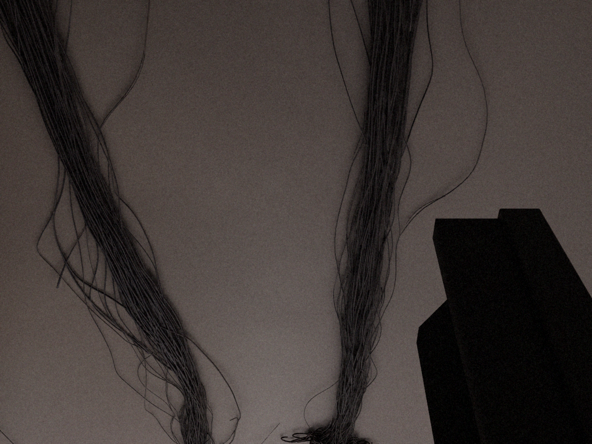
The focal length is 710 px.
point 584,364 or point 19,342 in front: point 584,364
less depth (point 520,284 vs point 364,360): point 520,284
point 193,119 depth estimate: 249 mm
farther from camera (point 11,143 vs point 151,380): point 151,380
